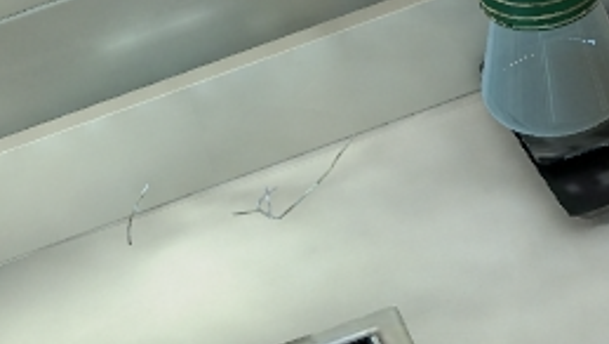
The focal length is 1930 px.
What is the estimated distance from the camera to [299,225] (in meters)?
1.498

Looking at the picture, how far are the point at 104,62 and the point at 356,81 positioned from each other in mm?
203

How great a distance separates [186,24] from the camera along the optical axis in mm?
1475

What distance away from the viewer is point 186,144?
1.521 metres

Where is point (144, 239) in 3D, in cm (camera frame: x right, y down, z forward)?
(-12.7, 5.3, 152.4)

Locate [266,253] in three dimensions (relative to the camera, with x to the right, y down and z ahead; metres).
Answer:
(-0.029, 0.062, 1.482)

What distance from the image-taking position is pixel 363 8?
1515 millimetres

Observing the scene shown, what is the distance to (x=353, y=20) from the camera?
1.506m

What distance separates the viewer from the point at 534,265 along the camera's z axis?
1413 millimetres

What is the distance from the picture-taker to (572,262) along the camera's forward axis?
1.407m

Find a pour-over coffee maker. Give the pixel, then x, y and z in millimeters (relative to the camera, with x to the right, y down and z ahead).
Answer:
(553,38), at (182, -97, 1417)

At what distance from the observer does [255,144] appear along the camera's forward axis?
1541 mm

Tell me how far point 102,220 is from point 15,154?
0.334 ft
